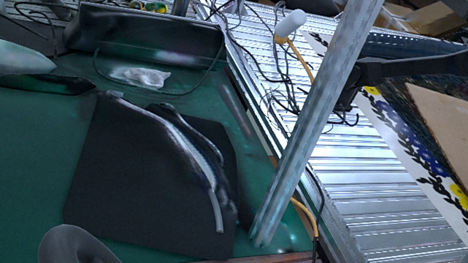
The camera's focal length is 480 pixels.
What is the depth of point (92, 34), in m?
0.999
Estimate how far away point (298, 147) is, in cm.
68.7
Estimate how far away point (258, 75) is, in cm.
118.7
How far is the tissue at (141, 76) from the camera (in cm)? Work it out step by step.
True span ≈ 8.5 cm
Endpoints: (124, 73), (163, 80)
Span in pixels = √((163 − 124)² + (80 − 73)²) = 40 px
Depth = focal length × true span / span in pixels = 480 × 8.5 / 40 = 102.0 cm
